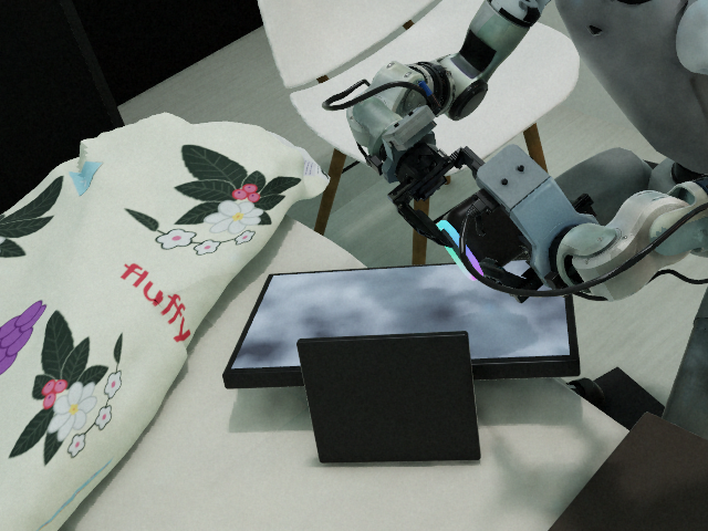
- The spot at (312, 101) closer than the monitor seen at (339, 343)?
1. Yes 2. No
- 2
- The monitor seen at (339, 343) to the spot at (312, 101), how far?
1. 1.0 feet 2. 1.6 feet 3. 2.7 feet 4. 4.4 feet
- 3
- How far is the spot at (633, 291) from the spot at (621, 301)?
1. 0.8 feet 2. 7.2 feet 3. 1.7 feet 4. 3.5 feet
- 4
- Distance from the spot at (583, 158) to the spot at (608, 40)?
1. 5.5 feet 2. 8.0 feet 3. 3.8 feet
- 3
